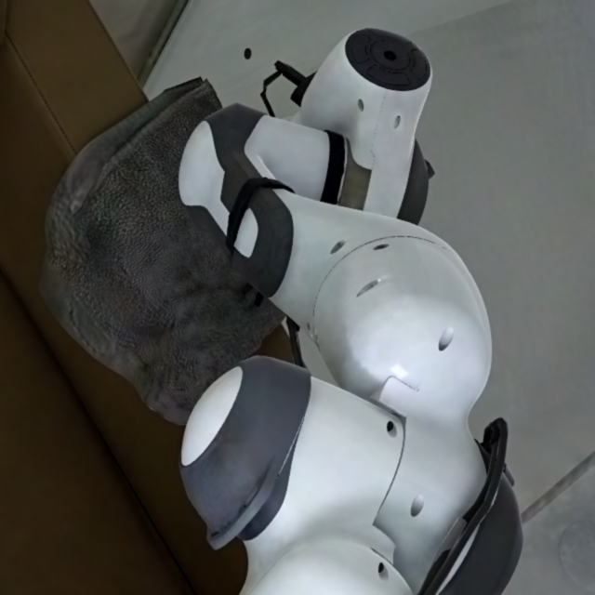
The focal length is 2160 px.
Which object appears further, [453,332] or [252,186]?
[252,186]

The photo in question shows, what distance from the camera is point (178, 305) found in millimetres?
1906

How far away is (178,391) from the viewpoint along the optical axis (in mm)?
1896

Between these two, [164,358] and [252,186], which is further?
[164,358]

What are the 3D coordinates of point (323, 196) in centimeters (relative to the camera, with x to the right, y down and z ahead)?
(1.9, -7.4, 159.7)

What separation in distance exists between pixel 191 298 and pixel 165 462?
212 millimetres

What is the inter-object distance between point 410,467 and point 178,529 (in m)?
0.839

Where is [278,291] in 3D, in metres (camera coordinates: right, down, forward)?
(-0.013, -0.004, 1.449)

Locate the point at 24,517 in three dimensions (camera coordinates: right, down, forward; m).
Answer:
(-0.259, 0.208, 2.049)

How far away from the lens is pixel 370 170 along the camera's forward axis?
161.4cm

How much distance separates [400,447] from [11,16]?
0.896 metres

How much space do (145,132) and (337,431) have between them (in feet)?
2.600

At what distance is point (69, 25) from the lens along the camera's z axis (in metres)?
2.045

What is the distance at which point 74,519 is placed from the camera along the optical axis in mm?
2072

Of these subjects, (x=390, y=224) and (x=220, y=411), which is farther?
(x=390, y=224)

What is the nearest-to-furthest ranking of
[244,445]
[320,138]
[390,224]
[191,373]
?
1. [244,445]
2. [390,224]
3. [320,138]
4. [191,373]

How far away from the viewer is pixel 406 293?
131.4 centimetres

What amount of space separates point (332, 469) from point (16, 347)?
96.2 cm

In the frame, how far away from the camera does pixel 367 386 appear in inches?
51.65

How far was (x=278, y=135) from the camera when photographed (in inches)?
63.18

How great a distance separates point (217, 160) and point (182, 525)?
59.0cm

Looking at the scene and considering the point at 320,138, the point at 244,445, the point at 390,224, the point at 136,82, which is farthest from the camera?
the point at 136,82

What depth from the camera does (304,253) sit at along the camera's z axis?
4.690 feet
